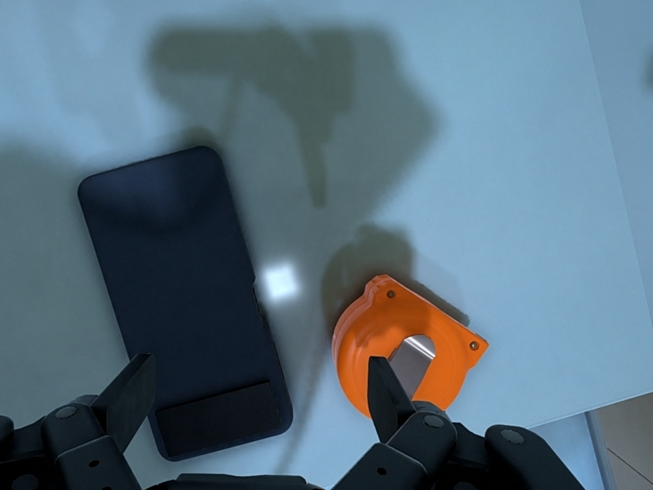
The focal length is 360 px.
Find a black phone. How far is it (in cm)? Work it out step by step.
Position in the image: (201, 398)
Edges: (144, 160), (227, 448)
Span in the image = sqrt((227 - 144)^2 + (448 - 160)^2) = 300 px
Actual span ≈ 16.5 cm
Depth = focal length * actual span / span in the image = 360 * 16.5 / 300 = 19.8 cm
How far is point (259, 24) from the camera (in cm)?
19.8
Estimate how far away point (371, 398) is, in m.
0.14
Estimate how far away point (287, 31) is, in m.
0.20
